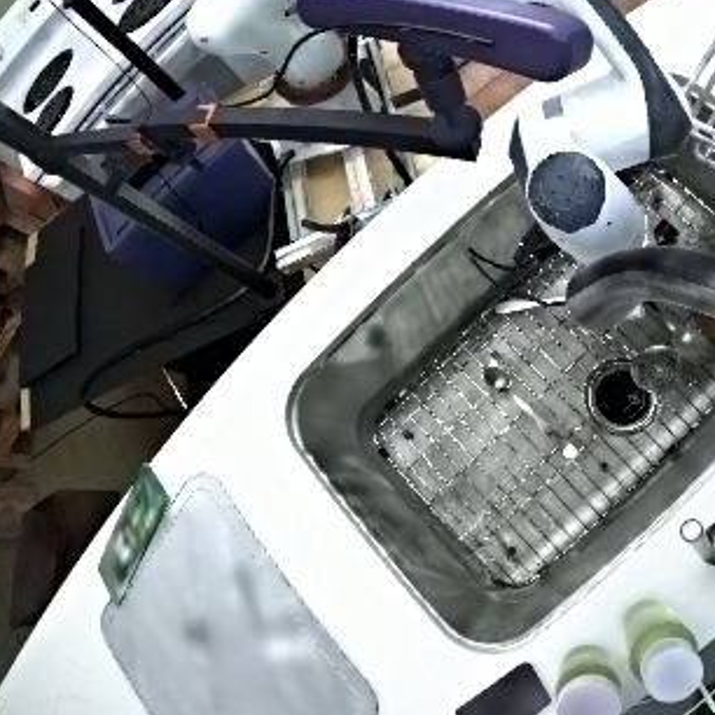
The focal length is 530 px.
Would the drying mat at <230, 676> be more than 100 cm from the camera in this shot? Answer yes or no.
Answer: No
Would the green rectangular slab at <113, 559> be more than 50 cm from the camera in this shot? Answer yes or no.
Answer: Yes
Would the point at <384, 396> be more than 40 cm from the camera in this shot? Answer yes or no.
Answer: Yes
Would the point at <660, 237> be more than 120 cm from the camera in this shot? Answer yes or no.
Answer: No
Would the point at <307, 618> be more than 100 cm from the camera in this shot? Answer yes or no.
Answer: No
Would the point at <209, 559> be more than 100 cm from the camera in this shot? Answer yes or no.
Answer: No
Find the distance between the point at <344, 220> and the camera. Tell me briefly.
Answer: Approximately 89.3 cm.
Work out how far the point at <466, 396> is from the camera's viewpoint. Answer in a sentence.
Answer: The depth is 82.4 cm.
